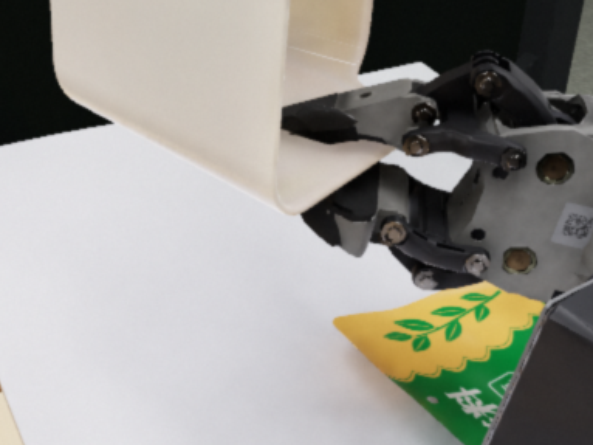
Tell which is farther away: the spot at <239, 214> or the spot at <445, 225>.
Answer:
The spot at <239, 214> is farther.
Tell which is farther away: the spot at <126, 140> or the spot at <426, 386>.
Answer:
The spot at <126, 140> is farther.
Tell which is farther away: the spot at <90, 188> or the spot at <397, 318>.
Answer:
The spot at <90, 188> is farther.
